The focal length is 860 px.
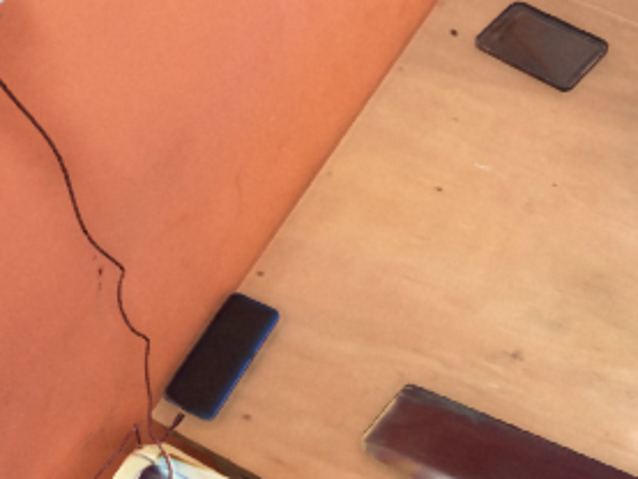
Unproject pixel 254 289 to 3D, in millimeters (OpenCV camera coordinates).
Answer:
(-85, 65, 1136)

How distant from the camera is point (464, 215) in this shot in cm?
114.8

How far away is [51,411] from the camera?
894 mm

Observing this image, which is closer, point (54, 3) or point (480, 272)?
point (54, 3)

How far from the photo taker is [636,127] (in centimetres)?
118.3

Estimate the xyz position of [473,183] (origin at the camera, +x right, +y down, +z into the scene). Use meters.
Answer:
(0.213, -0.078, 1.175)

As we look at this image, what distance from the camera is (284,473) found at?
99.3 cm

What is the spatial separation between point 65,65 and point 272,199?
0.453 meters

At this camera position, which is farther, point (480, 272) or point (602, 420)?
point (480, 272)

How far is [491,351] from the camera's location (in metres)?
1.034

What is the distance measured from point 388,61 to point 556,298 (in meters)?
0.472

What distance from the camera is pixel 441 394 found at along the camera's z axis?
1014mm

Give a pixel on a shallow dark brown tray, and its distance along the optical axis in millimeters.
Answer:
(533,35), 1308 millimeters

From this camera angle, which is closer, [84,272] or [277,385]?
[84,272]

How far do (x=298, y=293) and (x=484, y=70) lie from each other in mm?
461

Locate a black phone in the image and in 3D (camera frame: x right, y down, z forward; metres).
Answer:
[206, 378], at (-0.138, 0.171, 1.063)

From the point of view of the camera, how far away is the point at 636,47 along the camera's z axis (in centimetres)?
126.5

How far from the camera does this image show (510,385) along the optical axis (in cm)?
100.6

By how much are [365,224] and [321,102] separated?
178 mm
